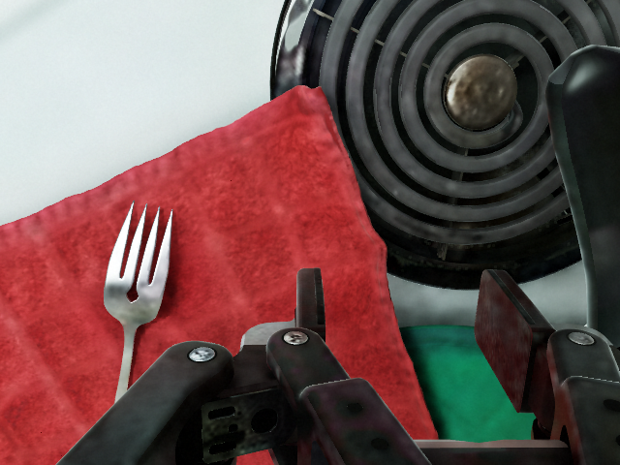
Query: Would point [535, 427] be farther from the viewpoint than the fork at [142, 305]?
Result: nope
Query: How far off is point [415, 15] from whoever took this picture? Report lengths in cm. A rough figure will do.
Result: 23 cm
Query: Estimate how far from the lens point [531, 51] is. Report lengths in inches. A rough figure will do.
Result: 9 in
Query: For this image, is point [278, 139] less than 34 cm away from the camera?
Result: yep
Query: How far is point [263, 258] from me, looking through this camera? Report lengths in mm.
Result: 275 mm
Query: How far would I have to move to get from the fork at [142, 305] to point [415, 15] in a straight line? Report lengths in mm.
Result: 170 mm
